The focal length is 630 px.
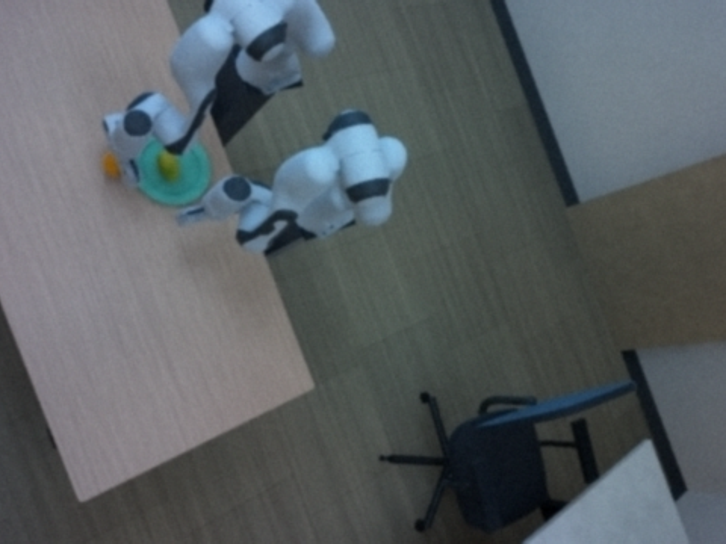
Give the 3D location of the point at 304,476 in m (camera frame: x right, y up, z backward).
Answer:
(-0.252, -0.886, -2.741)

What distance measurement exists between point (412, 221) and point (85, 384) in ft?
6.377

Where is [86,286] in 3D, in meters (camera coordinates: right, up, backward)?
(-0.779, -0.041, -1.796)

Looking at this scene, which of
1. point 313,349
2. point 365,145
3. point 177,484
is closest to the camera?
point 365,145

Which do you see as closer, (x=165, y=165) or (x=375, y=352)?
(x=165, y=165)

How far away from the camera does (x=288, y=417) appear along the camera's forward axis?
275.1 cm

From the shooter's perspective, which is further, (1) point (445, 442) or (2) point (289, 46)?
(1) point (445, 442)

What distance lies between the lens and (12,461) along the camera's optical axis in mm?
2205

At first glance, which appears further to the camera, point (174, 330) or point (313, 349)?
point (313, 349)

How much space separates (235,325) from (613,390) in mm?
1317

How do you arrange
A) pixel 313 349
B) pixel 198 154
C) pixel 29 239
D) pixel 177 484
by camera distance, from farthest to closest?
pixel 313 349 → pixel 177 484 → pixel 198 154 → pixel 29 239

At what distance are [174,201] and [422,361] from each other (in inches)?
64.62

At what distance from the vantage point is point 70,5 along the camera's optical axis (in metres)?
1.918

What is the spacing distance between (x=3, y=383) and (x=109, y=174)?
92.8 cm

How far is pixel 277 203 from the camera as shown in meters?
1.537

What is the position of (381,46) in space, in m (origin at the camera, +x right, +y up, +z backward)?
(0.102, 1.218, -3.414)

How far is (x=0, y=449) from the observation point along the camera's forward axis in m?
2.193

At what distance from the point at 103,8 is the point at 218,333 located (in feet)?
3.501

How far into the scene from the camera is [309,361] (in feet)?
9.357

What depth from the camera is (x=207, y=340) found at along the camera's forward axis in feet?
6.382

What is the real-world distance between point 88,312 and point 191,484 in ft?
3.333

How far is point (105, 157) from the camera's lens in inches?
72.37

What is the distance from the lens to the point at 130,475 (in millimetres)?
1765
